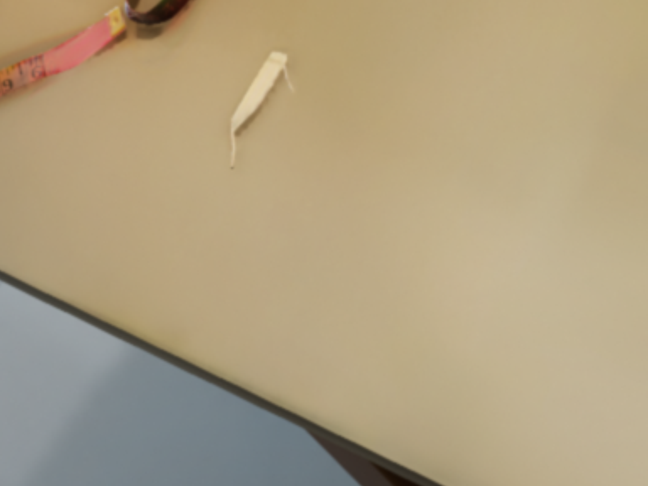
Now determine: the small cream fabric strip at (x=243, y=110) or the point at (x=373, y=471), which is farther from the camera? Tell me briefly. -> The point at (x=373, y=471) is further away.
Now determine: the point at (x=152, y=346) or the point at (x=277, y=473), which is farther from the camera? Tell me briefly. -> The point at (x=277, y=473) is further away.
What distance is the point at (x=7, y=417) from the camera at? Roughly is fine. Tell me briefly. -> That's 3.3 metres.
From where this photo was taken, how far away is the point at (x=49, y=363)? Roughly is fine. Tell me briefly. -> I'd estimate 3.3 metres.
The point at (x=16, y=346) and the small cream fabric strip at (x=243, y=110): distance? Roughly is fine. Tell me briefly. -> It comes to 1.2 metres.
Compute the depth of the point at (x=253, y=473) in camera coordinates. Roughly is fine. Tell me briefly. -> It's 3.2 metres away.
